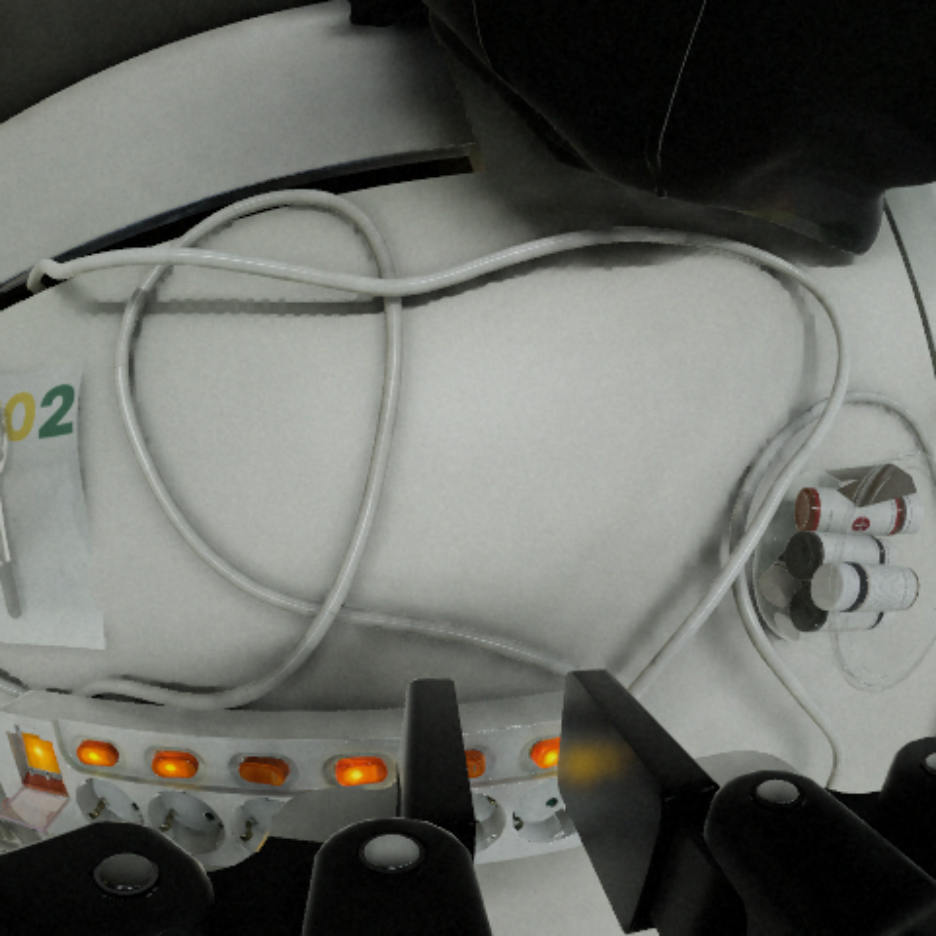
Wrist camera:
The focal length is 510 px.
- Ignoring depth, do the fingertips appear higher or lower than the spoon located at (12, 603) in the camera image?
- Lower
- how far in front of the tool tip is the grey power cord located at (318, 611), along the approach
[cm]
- 13.8 cm
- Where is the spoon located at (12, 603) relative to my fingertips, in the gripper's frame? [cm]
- Left 23.5 cm / down 2.8 cm / forward 13.5 cm
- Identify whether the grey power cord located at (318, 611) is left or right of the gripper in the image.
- Left
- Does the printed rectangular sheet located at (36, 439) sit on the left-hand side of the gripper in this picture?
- Yes
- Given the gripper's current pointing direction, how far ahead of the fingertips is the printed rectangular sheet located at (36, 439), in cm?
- 14.0 cm
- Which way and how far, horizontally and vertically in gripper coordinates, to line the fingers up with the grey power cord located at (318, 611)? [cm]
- Left 5.7 cm / down 1.6 cm
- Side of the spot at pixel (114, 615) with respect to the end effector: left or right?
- Left
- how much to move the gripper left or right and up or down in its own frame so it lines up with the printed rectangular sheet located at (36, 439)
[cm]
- Left 21.5 cm / up 6.1 cm
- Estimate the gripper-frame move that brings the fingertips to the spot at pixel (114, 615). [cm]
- Left 17.1 cm / down 2.9 cm / forward 15.0 cm
